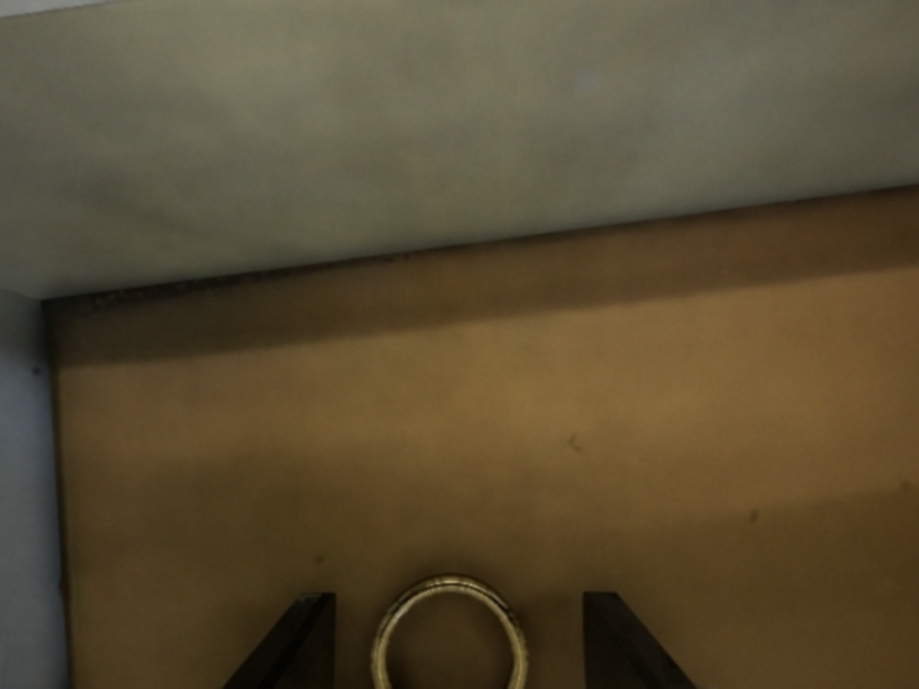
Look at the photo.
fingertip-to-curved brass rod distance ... 12 millimetres
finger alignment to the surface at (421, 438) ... left by 9 millimetres / up by 40 millimetres
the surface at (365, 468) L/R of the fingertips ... left
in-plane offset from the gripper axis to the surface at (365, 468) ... left by 22 millimetres / up by 33 millimetres
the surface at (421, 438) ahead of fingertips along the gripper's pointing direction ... 7 millimetres
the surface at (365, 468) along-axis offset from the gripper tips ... 8 millimetres
